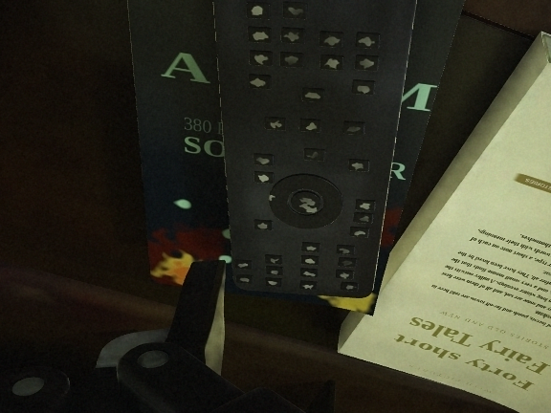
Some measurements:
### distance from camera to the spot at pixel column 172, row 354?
Roughly 112 millimetres.

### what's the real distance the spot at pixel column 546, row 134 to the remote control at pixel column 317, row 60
Roughly 102 millimetres.

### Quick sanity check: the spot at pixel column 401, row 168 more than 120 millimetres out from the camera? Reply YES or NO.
YES.

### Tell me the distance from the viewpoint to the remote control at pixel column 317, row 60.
Roughly 204 millimetres.

